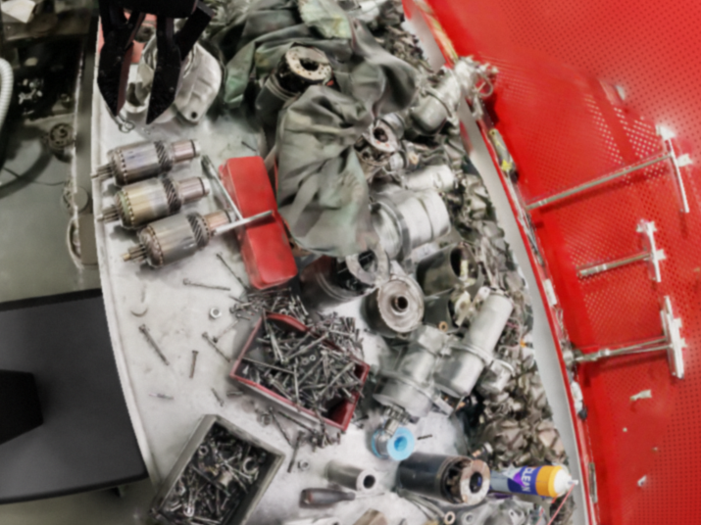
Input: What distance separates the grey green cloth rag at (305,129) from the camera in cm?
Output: 45
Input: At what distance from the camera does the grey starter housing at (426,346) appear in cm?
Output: 54
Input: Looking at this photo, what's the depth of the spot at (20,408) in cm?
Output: 59
